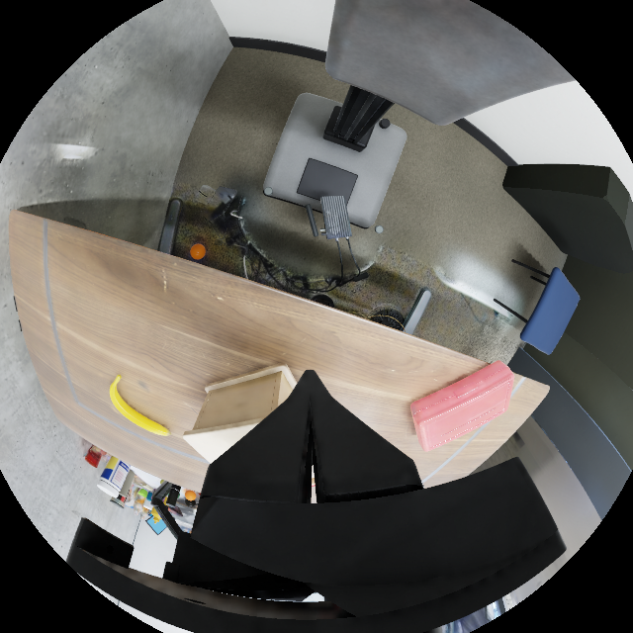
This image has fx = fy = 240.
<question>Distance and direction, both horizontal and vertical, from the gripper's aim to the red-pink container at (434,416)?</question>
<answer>Right 206 mm and down 224 mm</answer>
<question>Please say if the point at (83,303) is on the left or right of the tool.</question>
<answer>Left</answer>
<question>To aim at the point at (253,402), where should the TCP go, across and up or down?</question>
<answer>Left 75 mm and down 152 mm</answer>
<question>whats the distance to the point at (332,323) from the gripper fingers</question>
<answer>209 mm</answer>
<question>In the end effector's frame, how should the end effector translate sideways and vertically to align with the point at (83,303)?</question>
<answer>Left 402 mm and down 25 mm</answer>
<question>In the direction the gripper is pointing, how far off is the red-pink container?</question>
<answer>144 mm</answer>
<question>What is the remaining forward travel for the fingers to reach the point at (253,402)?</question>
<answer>132 mm</answer>
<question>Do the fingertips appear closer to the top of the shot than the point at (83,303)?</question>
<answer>No</answer>
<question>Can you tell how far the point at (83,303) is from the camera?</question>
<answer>286 mm</answer>
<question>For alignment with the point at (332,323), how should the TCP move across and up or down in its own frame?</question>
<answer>Right 32 mm and down 70 mm</answer>
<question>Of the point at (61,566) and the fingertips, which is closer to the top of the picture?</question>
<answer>The fingertips</answer>
